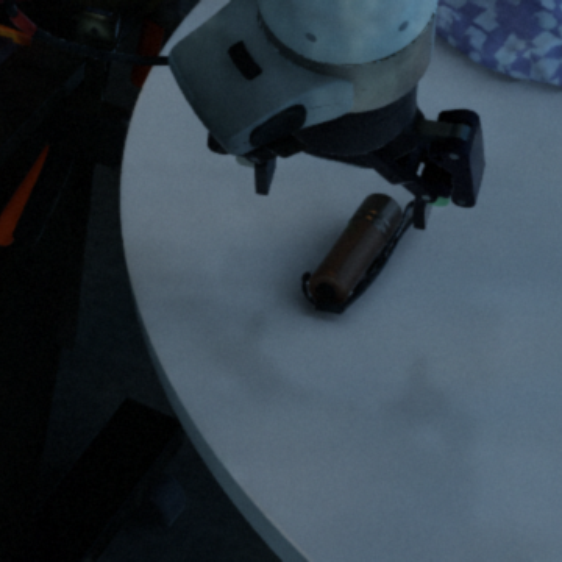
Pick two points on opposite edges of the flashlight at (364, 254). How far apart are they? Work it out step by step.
Physical span ≈ 3.3 cm
Edges: (340, 235), (382, 269)
Span in the image = √((382 − 340)² + (269 − 235)²) = 54 px
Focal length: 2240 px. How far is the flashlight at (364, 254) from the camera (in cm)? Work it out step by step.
Distance from the camera = focal length × physical span / span in the image = 2240 × 3.3 / 54 = 136.9 cm
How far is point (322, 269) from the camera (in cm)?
131.8
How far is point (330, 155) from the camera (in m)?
1.221
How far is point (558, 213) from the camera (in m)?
1.419
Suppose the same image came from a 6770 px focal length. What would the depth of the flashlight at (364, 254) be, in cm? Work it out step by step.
Distance from the camera = focal length × physical span / span in the image = 6770 × 3.3 / 54 = 413.7 cm
